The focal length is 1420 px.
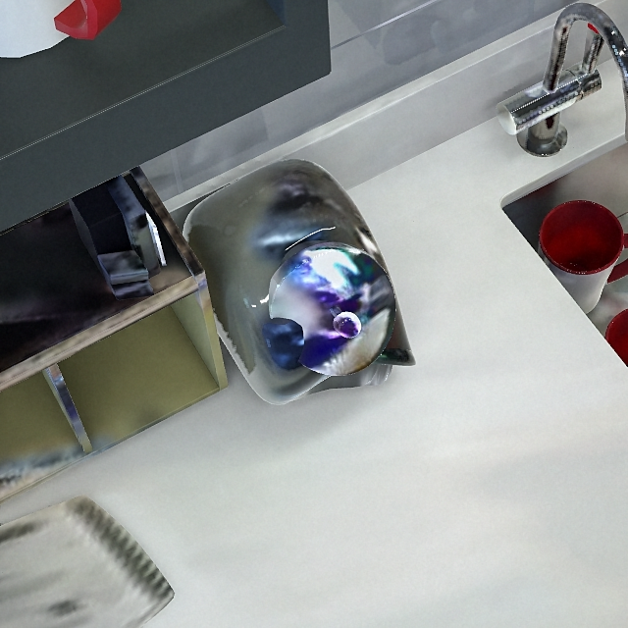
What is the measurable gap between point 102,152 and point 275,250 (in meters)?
0.499

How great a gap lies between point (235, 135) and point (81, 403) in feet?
0.940

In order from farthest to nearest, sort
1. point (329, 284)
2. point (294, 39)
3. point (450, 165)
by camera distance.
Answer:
point (450, 165) > point (329, 284) > point (294, 39)

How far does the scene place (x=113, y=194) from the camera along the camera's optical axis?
3.639 feet

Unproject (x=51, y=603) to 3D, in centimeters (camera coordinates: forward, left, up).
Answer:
(122.9, 22.7, -25.0)

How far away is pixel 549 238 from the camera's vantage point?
1524 mm

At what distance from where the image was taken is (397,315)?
1245mm

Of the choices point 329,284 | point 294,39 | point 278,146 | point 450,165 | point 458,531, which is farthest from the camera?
point 450,165

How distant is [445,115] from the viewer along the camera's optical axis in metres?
1.433

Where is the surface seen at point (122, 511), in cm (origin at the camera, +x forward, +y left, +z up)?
(127.9, 17.2, -17.8)

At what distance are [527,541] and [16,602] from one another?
0.448 m

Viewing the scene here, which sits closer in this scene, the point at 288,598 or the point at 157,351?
the point at 288,598

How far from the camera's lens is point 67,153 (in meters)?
0.684

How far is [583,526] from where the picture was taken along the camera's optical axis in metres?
1.252

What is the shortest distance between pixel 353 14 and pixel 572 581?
0.530m

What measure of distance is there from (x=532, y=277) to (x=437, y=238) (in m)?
0.102

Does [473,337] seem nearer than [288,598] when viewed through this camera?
No

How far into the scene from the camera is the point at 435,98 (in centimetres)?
139.9

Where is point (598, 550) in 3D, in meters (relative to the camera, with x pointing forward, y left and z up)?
(1.240, -0.247, -0.206)

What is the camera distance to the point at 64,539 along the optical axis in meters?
1.261

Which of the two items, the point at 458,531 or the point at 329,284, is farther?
the point at 458,531

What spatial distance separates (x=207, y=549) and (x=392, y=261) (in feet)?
1.123

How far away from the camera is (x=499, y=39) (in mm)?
1402
